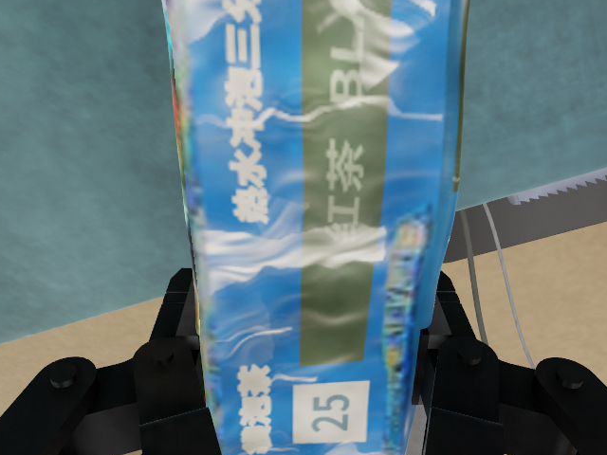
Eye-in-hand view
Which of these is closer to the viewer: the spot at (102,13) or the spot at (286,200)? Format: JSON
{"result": "spot at (286,200)"}
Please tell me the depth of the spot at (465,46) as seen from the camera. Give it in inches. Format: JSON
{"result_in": 4}
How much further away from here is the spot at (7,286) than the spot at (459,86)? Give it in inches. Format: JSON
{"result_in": 12}
